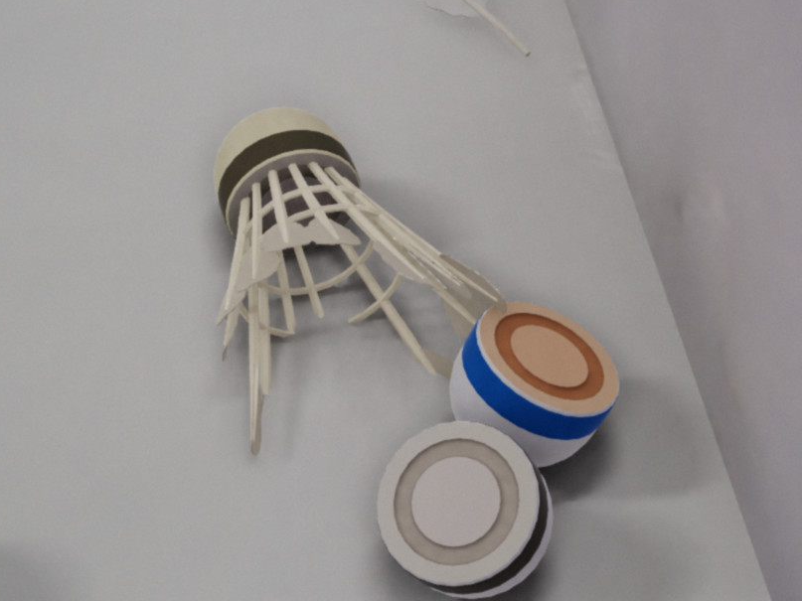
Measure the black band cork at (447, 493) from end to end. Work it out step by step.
True span ≈ 2.8 cm
Opposite edges: (401, 447), (528, 574)
Apparent span = √((528 - 401)² + (574 - 447)²) = 180 px
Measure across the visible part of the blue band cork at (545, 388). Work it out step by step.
True span ≈ 2.6 cm
Opposite edges: (464, 341), (603, 422)
Apparent span = √((603 - 464)² + (422 - 341)²) = 161 px
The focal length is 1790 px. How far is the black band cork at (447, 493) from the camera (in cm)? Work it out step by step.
Depth = focal length · true span / apparent span = 1790 · 2.8 / 180 = 27.8 cm
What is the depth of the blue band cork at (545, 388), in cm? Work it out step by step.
Depth = focal length · true span / apparent span = 1790 · 2.6 / 161 = 28.9 cm
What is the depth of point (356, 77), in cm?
38.5
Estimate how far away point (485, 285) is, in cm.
30.5
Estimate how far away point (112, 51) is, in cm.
39.1
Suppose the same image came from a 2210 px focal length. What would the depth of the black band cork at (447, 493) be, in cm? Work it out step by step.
Depth = focal length · true span / apparent span = 2210 · 2.8 / 180 = 34.4 cm
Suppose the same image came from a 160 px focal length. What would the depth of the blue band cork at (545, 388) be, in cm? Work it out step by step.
Depth = focal length · true span / apparent span = 160 · 2.6 / 161 = 2.6 cm
